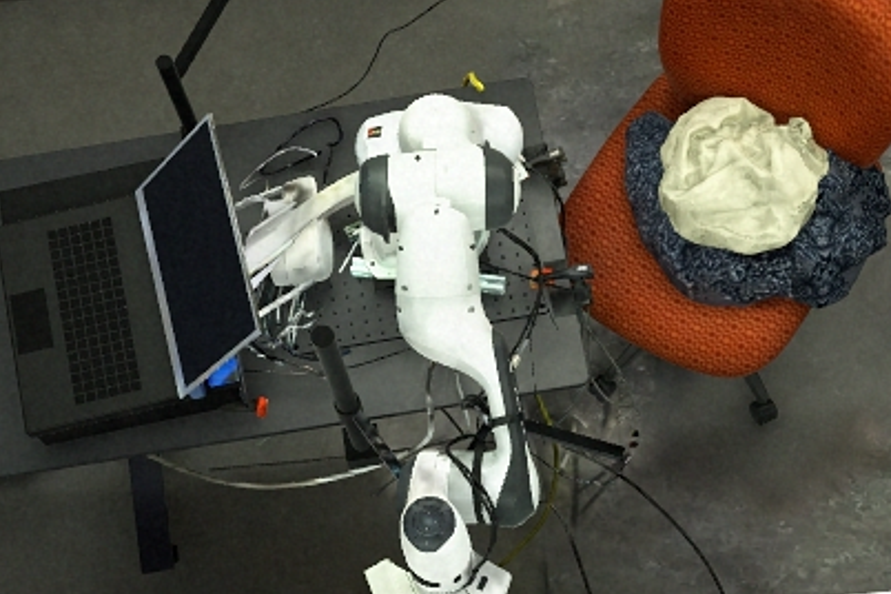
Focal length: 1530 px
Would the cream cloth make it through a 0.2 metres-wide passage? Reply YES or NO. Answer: NO
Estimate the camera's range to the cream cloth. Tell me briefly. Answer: It's 2.78 metres away.
